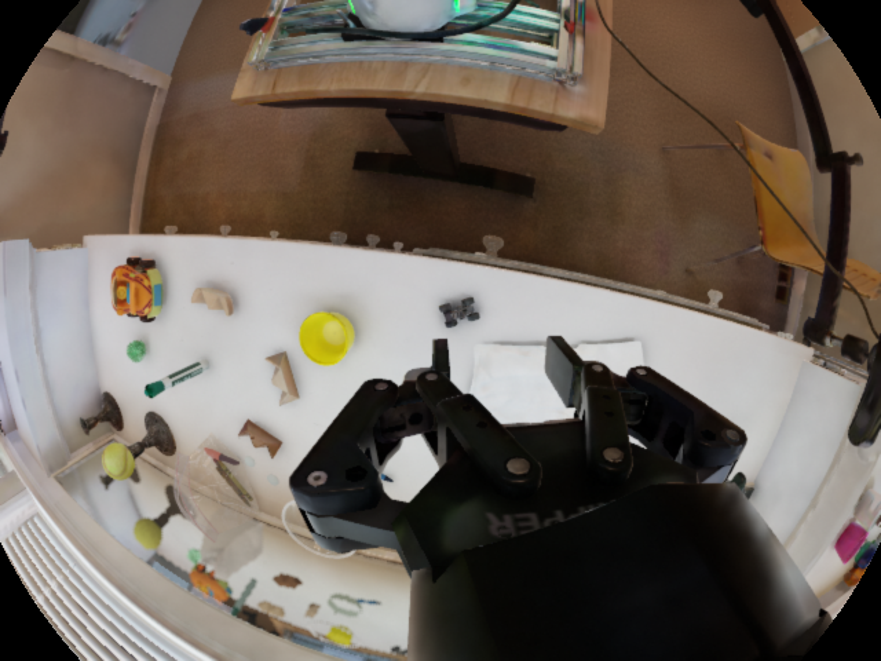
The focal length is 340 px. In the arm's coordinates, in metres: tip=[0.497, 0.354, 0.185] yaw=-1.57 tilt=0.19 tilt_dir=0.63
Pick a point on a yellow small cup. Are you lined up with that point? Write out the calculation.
Yellow small cup: pixel (329, 333)
Spot straight below the gripper: (485, 303)
Gap right in the picture ~ -0.177 m
Gap up in the picture ~ -0.031 m
Picture right, in the arm's axes = (cos(yaw), sin(yaw)) = (cos(-1.57), sin(-1.57)) = (0.001, -1.000)
Picture up, in the arm's axes = (-sin(yaw), cos(yaw)) = (1.000, 0.001)
Move = gap right * picture right + gap up * picture up = -0.177 * (0.001, -1.000) + (-0.031) * (1.000, 0.001) = (-0.031, 0.177) m
Target = tip + move = (0.497, 0.354) + (-0.031, 0.177) = (0.466, 0.531) m
Distance to move = sqrt((-0.031)**2 + 0.177**2) = 0.180 m
Lined up (within 0.02 m)? 0.180 >= 0.02, so no
